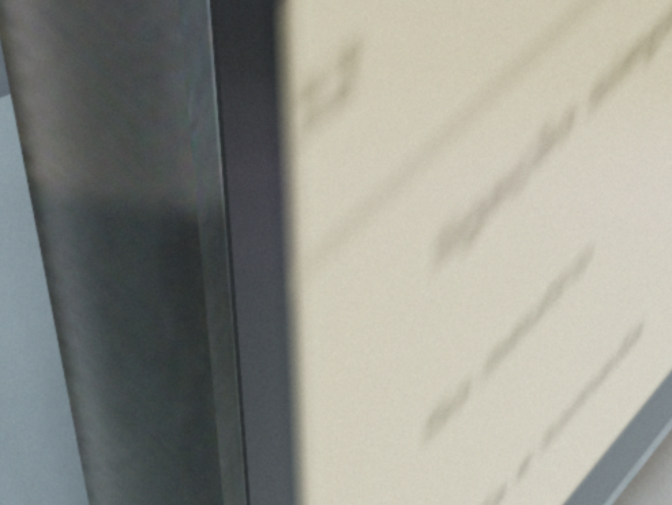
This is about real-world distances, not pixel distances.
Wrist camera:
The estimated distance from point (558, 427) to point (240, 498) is 4.7 centimeters.
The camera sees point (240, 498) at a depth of 8.5 centimeters.
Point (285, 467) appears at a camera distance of 8.7 centimeters.
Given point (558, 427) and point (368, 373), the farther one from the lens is point (558, 427).
